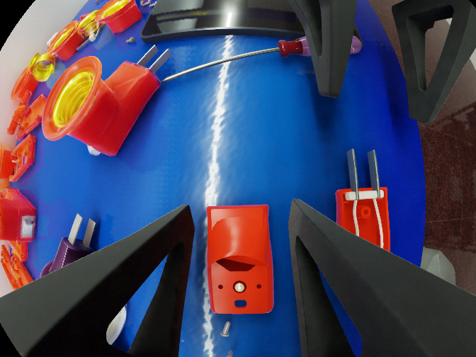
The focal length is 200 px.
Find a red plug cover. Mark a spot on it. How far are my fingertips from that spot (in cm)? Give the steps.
Where the fingertips would meet: pixel (240, 214), depth ≈ 8.1 cm
Red plug cover: pixel (246, 238), depth ≈ 8.0 cm
Ahead = object depth - fingertip depth = 8.0 - 8.1 = -0.1 cm
Right of the fingertips ≈ 0.2 cm
Down from the fingertips ≈ 1.0 cm
Distance = √(ahead² + right² + down²) = √((-0.1)² + 0.2² + 1.0²) = 1.0 cm
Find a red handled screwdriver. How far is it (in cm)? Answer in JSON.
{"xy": [292, 46], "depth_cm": 9.2}
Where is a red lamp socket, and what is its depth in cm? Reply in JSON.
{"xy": [91, 105], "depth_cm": 5.9}
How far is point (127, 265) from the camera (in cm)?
3.5
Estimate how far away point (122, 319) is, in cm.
8.4
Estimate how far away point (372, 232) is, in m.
0.09
